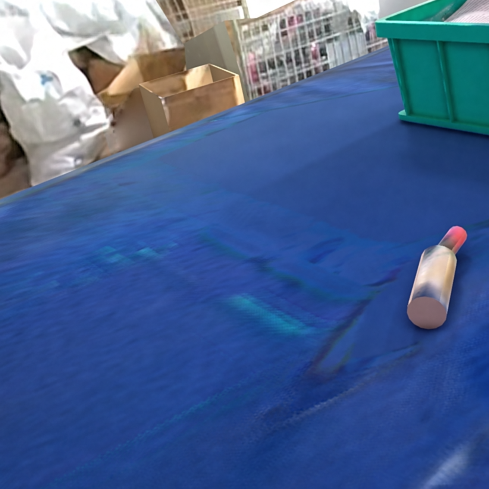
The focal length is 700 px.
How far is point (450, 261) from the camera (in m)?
0.615
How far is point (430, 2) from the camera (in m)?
1.034
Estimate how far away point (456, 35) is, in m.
0.877
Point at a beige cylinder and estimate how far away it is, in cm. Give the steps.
Pixel: (443, 257)
Edges: (417, 271), (453, 280)
Size in the image = √((453 − 417)² + (280 − 271)²) = 37 px
Physical size ≈ 3.2 cm
Depth = focal length × physical size ÷ size in the image = 700 × 3.2 ÷ 37 = 60.5 cm
